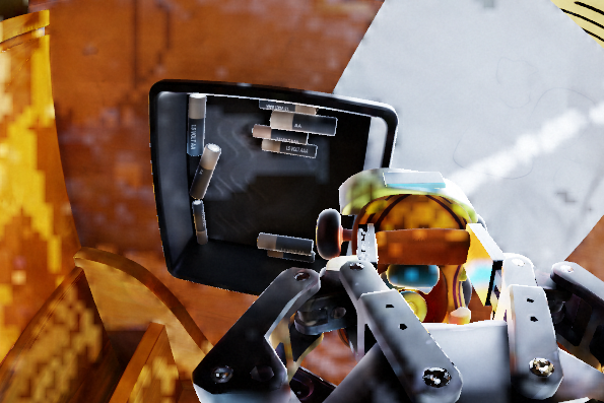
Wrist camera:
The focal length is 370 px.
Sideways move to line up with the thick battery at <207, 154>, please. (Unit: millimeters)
146 mm to the left
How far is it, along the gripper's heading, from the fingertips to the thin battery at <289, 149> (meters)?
0.115 m
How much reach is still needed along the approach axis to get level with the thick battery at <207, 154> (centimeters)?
11.3 cm
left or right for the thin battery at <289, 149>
Left
